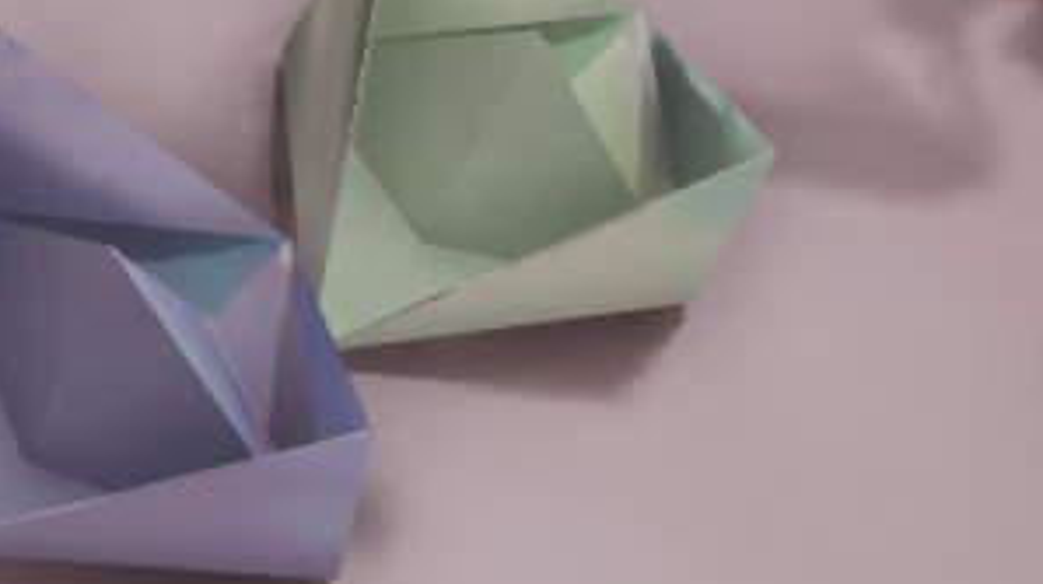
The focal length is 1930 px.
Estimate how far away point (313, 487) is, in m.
0.157
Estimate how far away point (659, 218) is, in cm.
17.7
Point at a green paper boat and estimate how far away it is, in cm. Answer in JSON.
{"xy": [533, 78], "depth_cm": 18.1}
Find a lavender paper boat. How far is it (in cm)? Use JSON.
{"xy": [117, 285], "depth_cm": 16.1}
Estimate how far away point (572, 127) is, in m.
0.184
